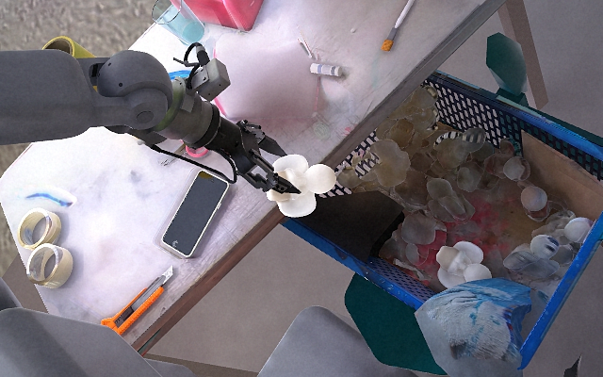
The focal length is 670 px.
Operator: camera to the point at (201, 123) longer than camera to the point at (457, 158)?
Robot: No.
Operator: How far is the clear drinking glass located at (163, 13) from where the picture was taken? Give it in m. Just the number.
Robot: 1.37
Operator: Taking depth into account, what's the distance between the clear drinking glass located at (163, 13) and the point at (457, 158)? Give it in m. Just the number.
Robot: 0.67
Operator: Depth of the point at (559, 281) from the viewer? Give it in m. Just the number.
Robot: 1.24
